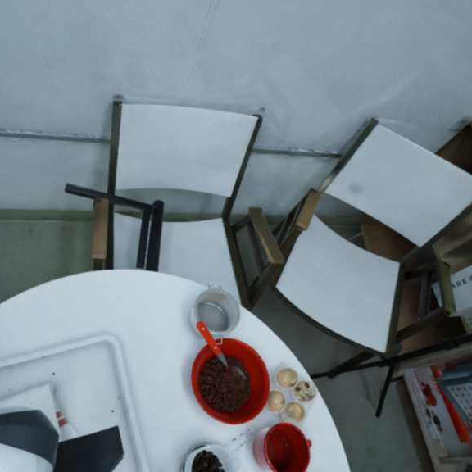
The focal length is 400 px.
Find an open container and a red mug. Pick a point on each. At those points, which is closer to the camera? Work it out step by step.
Open container: at (219, 321), depth ≈ 91.3 cm
Red mug: at (288, 440), depth ≈ 81.2 cm
Comparison: 81.2 < 91.3
Closer to the camera: red mug
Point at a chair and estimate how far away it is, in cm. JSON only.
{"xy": [204, 147], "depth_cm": 127.3}
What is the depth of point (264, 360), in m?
0.90
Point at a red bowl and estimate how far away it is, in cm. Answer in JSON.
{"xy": [256, 393], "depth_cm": 82.8}
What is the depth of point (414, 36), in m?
1.07
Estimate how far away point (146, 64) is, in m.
1.06
